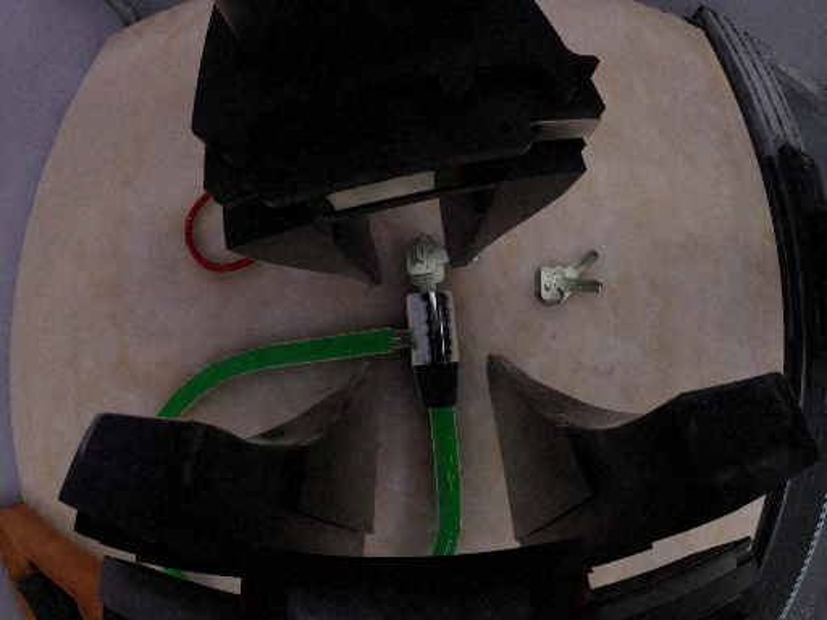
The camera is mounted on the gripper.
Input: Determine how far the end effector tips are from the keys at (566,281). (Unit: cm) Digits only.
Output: 9.3
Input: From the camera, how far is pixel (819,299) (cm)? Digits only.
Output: 16.1
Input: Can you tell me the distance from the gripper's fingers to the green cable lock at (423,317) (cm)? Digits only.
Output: 2.9
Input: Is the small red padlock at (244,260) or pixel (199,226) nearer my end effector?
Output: small red padlock at (244,260)
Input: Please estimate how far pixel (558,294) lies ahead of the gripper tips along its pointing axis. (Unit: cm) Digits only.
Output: 4.6
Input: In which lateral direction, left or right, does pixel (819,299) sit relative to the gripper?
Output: right
